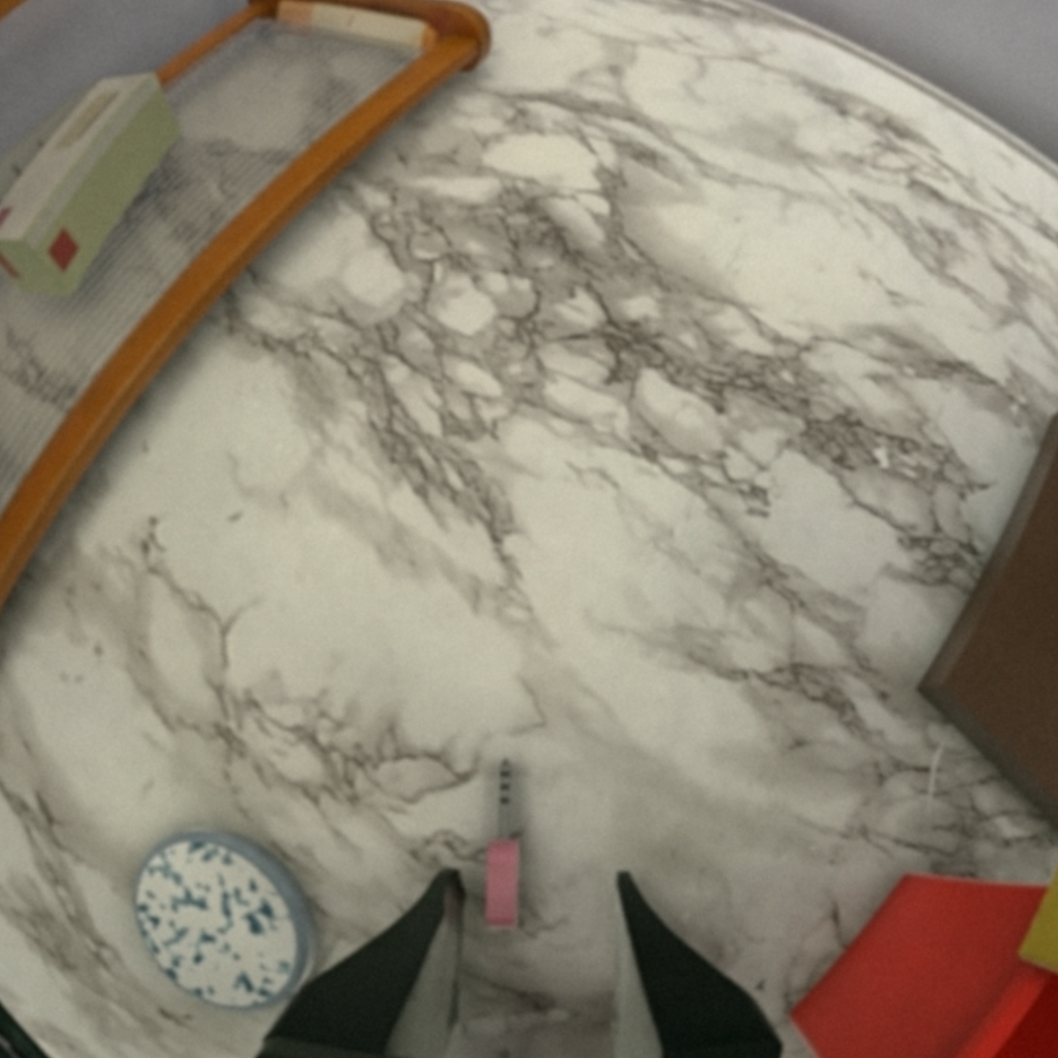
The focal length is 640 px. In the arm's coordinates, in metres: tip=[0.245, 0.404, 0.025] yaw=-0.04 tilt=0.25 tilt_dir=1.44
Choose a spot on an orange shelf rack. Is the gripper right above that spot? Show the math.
Orange shelf rack: at (62, 387)
Going straight down, the gripper lands at: (530, 897)
Gap right in the picture ≈ -0.191 m
Gap up in the picture ≈ 0.166 m
Picture right, in the arm's axes = (cos(yaw), sin(yaw)) = (cos(-0.04), sin(-0.04)) = (0.999, -0.040)
Picture up, in the arm's axes = (-sin(yaw), cos(yaw)) = (0.040, 0.999)
Move = gap right * picture right + gap up * picture up = -0.191 * (0.999, -0.040) + 0.166 * (0.040, 0.999) = (-0.184, 0.173) m
Goal = tip + move = (0.245, 0.404) + (-0.184, 0.173) = (0.061, 0.577) m
Distance to move = sqrt((-0.184)^2 + 0.173^2) = 0.253 m
Lined up (within 0.02 m)? 0.253 >= 0.02, so no
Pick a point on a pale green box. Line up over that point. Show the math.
Pale green box: at (92, 199)
Going straight down, the gripper lands at: (530, 897)
Gap right in the picture ≈ -0.199 m
Gap up in the picture ≈ 0.251 m
Picture right, in the arm's axes = (cos(yaw), sin(yaw)) = (cos(-0.04), sin(-0.04)) = (0.999, -0.040)
Picture up, in the arm's axes = (-sin(yaw), cos(yaw)) = (0.040, 0.999)
Move = gap right * picture right + gap up * picture up = -0.199 * (0.999, -0.040) + 0.251 * (0.040, 0.999) = (-0.189, 0.259) m
Goal = tip + move = (0.245, 0.404) + (-0.189, 0.259) = (0.056, 0.663) m
Distance to move = sqrt((-0.189)^2 + 0.259^2) = 0.321 m
Lined up to begin with (within 0.02 m)? 0.321 >= 0.02, so no
